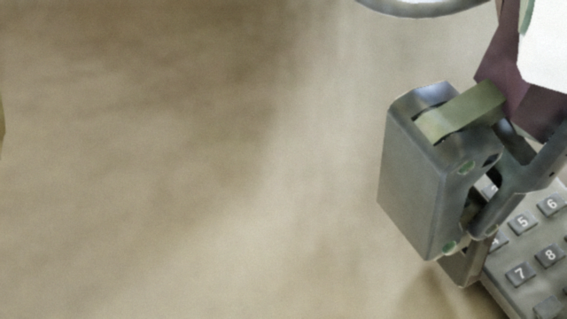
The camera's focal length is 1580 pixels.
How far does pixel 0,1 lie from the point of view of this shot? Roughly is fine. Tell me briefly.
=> That's 23 inches.
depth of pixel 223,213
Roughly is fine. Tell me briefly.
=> 22 inches from the camera.
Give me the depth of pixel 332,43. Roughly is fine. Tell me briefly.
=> Maybe 23 inches.
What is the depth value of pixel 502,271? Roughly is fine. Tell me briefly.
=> That's 21 inches.
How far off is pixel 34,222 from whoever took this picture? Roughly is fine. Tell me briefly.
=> Roughly 22 inches.
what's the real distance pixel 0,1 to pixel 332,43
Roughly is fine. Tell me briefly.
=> It comes to 5 inches.
